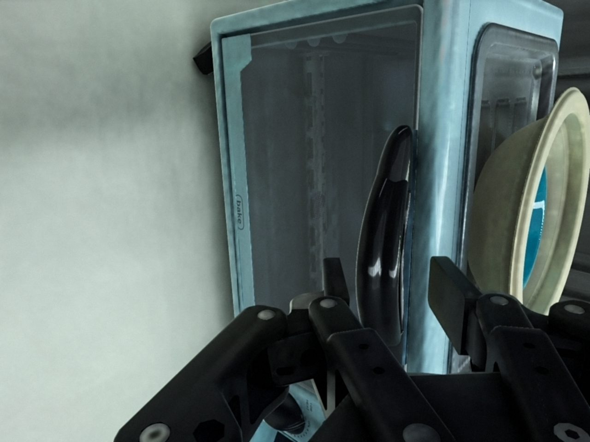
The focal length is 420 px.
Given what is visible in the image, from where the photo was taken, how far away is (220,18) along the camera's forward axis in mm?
284

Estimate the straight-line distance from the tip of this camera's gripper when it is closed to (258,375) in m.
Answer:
0.072

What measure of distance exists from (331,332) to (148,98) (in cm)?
24.8

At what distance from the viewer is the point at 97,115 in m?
0.276

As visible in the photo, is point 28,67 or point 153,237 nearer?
point 28,67

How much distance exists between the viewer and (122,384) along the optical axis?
0.322 meters

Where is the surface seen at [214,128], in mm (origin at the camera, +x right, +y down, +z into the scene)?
(-66, -75, 343)

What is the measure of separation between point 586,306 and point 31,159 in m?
0.281

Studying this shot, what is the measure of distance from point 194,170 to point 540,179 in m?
0.251

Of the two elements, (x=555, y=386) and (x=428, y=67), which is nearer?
(x=555, y=386)

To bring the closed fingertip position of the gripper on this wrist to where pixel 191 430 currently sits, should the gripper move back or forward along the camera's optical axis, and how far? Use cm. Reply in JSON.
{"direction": "back", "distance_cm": 9.3}

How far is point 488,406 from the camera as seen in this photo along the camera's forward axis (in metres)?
0.087

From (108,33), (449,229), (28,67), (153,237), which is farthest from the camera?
(153,237)

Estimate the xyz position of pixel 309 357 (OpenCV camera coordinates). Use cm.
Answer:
(0.4, 3.9, 12.2)

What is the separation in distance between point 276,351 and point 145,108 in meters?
0.237

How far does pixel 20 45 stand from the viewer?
0.239 metres

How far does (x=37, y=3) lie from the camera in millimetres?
242

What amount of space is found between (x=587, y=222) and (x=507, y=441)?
194.1 cm

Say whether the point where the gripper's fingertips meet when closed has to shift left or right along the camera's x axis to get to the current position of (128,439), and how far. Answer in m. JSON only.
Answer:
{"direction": "left", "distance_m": 0.066}

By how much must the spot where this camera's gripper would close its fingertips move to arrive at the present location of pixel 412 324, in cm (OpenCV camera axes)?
(2.9, 3.4, 6.0)

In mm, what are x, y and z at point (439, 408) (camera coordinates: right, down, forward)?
(29, 38, 87)

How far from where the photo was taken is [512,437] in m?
0.078

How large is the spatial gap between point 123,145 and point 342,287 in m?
0.214

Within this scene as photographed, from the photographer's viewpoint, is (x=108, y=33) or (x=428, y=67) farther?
(x=108, y=33)

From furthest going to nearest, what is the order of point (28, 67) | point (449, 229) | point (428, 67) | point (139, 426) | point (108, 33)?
1. point (108, 33)
2. point (28, 67)
3. point (449, 229)
4. point (428, 67)
5. point (139, 426)

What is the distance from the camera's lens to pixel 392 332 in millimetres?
213

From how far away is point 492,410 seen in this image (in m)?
0.086
